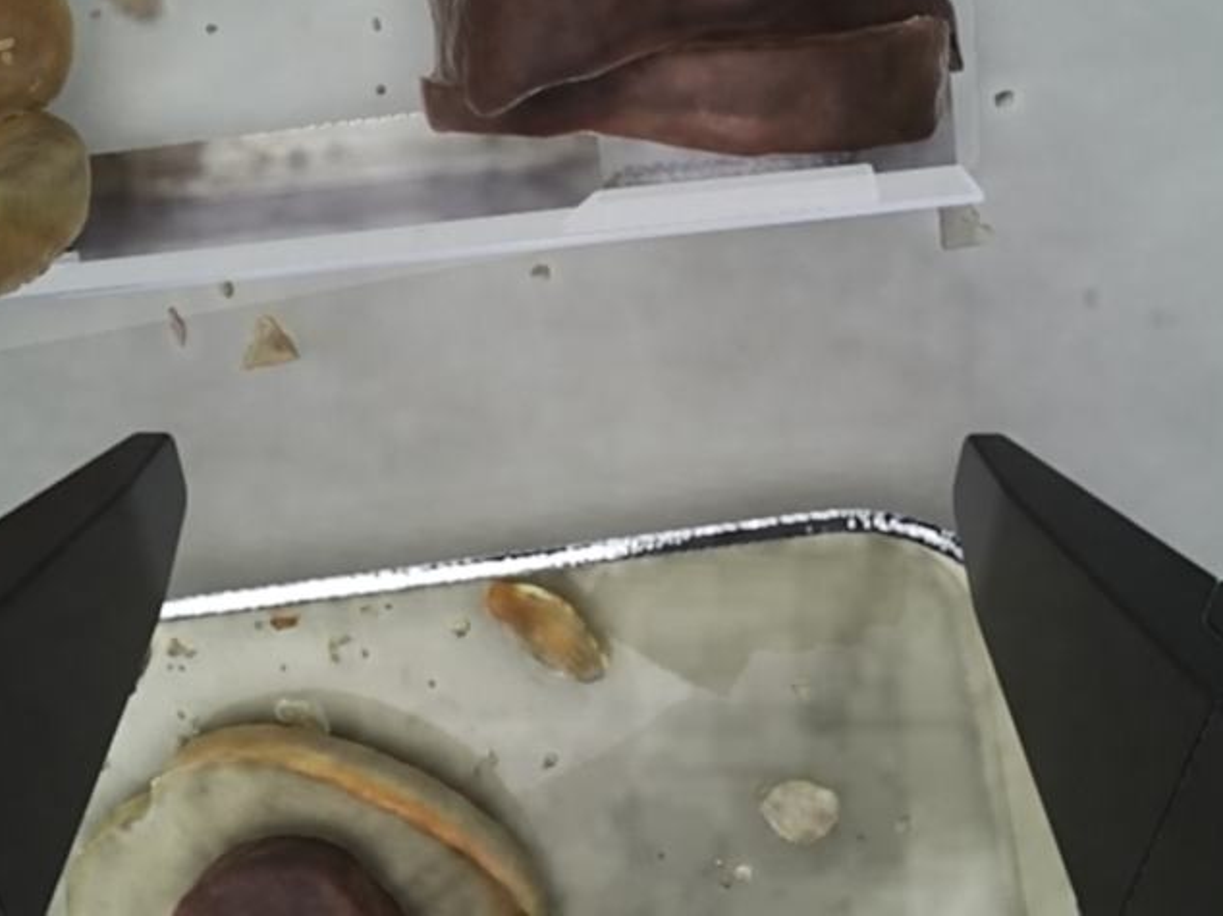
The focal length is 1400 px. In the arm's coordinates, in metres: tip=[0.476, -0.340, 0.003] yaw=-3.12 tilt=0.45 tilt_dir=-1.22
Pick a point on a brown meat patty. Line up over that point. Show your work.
Brown meat patty: pixel (822, 103)
Where the gripper would land: (649, 309)
Error right in the image ≈ 0.027 m
Error up in the image ≈ 0.037 m
Image right, in the arm's axes = (cos(yaw), sin(yaw)) = (cos(-3.12), sin(-3.12)) = (-1.000, -0.022)
Image up, in the arm's axes = (-sin(yaw), cos(yaw)) = (0.022, -1.000)
Move = error right · image right + error up · image up = 0.027 · (-1.000, -0.022) + 0.037 · (0.022, -1.000) = (-0.026, -0.038) m
Target = tip + move = (0.476, -0.340) + (-0.026, -0.038) = (0.450, -0.378) m
Distance to move = √((-0.026)² + (-0.038)²) = 0.046 m
Already lined up (within 0.02 m)? 0.046 ≥ 0.02, so no
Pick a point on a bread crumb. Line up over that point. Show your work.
Bread crumb: pixel (809, 812)
Where the gripper would land: (649, 309)
Error right in the image ≈ 0.029 m
Error up in the image ≈ -0.085 m
Image right, in the arm's axes = (cos(yaw), sin(yaw)) = (cos(-3.12), sin(-3.12)) = (-1.000, -0.022)
Image up, in the arm's axes = (-sin(yaw), cos(yaw)) = (0.022, -1.000)
Move = error right · image right + error up · image up = 0.029 · (-1.000, -0.022) + (-0.085) · (0.022, -1.000) = (-0.031, 0.084) m
Target = tip + move = (0.476, -0.340) + (-0.031, 0.084) = (0.445, -0.256) m
Distance to move = √((-0.031)² + 0.084²) = 0.090 m
Already lined up (within 0.02 m)? 0.090 ≥ 0.02, so no
